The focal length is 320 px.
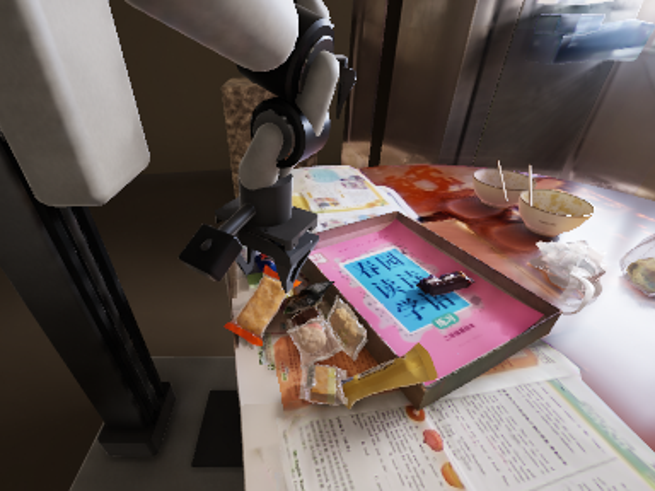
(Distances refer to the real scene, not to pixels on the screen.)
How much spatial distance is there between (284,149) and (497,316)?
0.374 m

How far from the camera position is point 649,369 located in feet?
1.376

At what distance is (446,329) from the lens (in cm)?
43.4

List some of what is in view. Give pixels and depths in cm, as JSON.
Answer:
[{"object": "clear packet", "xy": [313, 346], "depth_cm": 37.1}, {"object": "cracker packet", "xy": [266, 294], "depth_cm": 42.6}, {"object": "yellow stick packet", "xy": [364, 382], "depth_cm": 33.6}, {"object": "cream bowl", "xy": [560, 207], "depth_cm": 69.8}, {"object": "cardboard box lid", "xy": [509, 287], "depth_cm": 48.1}, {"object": "crumpled white plastic bag", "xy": [587, 273], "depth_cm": 50.1}]

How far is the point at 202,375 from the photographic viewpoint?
3.113ft

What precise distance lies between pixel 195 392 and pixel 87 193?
74.3 centimetres

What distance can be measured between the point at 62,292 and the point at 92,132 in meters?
0.298

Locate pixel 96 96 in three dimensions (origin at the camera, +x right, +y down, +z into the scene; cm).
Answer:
(-27.7, -17.9, 35.4)

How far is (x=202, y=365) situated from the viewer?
3.208 feet

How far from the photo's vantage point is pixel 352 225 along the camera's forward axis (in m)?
0.593

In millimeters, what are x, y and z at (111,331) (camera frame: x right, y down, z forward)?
(-411, 164, 565)

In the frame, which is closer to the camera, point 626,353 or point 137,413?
point 626,353

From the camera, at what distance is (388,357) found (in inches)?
14.56

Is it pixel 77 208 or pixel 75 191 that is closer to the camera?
pixel 75 191

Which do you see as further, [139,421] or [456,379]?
[139,421]

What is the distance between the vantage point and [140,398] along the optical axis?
0.675m

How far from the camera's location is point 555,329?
0.462 metres

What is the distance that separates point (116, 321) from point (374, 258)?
0.511m
